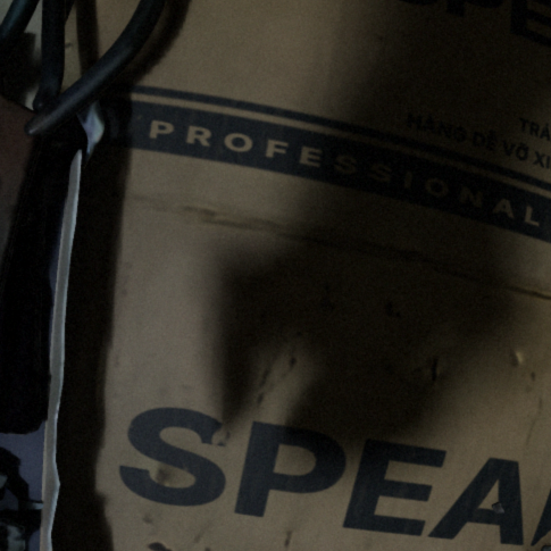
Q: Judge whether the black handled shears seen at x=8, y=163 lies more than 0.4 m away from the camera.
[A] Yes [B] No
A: B
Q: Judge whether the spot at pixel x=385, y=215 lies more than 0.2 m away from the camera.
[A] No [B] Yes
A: B
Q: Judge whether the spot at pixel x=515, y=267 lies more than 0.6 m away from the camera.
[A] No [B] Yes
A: A
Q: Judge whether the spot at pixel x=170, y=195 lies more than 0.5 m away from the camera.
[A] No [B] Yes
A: A
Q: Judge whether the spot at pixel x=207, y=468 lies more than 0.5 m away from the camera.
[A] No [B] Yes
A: A
